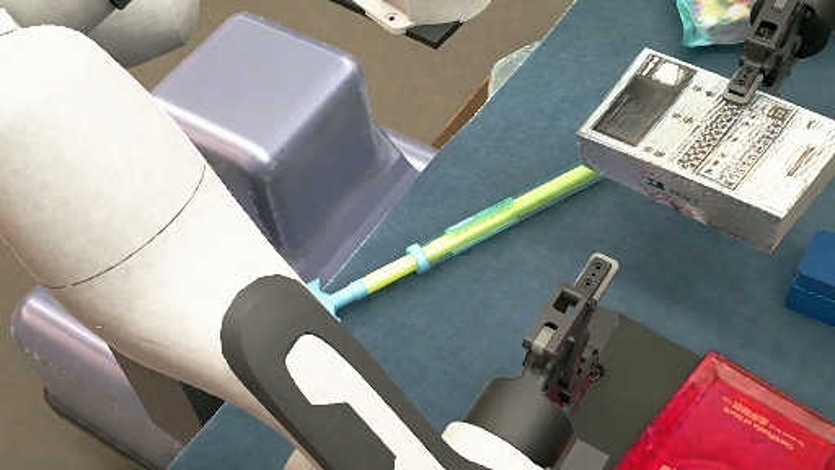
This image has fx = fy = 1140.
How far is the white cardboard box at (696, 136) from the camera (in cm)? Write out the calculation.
Physical span ~ 19.2 cm
Endpoints: (606, 94), (818, 195)
Apparent span = sqrt((818 - 606)**2 + (195 - 94)**2) = 235 px
Depth = focal length * physical span / apparent span = 1140 * 19.2 / 235 = 93.1 cm
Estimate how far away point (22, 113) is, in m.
0.536
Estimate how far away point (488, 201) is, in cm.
121.1
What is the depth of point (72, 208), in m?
0.554
